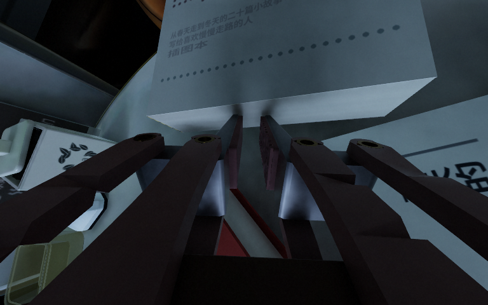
### To grab the white jar lid at (13, 161), do I steer left or right?
left

### Compute the distance along the gripper's forward axis from the finger tips to the white jar lid at (13, 161). Answer in mm. Just the number.
27

